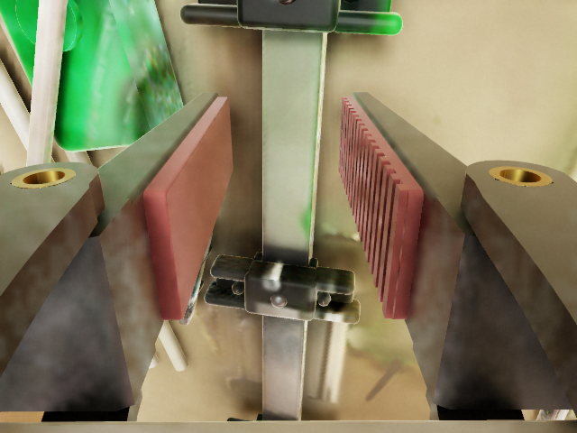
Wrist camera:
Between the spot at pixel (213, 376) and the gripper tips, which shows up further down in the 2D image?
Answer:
the spot at pixel (213, 376)
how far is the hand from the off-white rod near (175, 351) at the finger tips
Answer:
12.1 cm
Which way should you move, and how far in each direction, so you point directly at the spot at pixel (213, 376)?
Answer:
3.5 cm left; 12.5 cm down
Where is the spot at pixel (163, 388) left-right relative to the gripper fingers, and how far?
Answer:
6.1 cm left
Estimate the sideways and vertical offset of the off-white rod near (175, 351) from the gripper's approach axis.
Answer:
5.0 cm left; 10.6 cm down
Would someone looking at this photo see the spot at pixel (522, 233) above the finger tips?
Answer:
no
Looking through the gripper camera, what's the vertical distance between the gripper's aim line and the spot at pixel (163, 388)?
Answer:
13.8 cm down
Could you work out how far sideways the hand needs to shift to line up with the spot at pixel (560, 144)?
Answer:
8.2 cm right
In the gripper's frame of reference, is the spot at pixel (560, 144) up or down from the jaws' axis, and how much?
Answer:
0.4 cm down
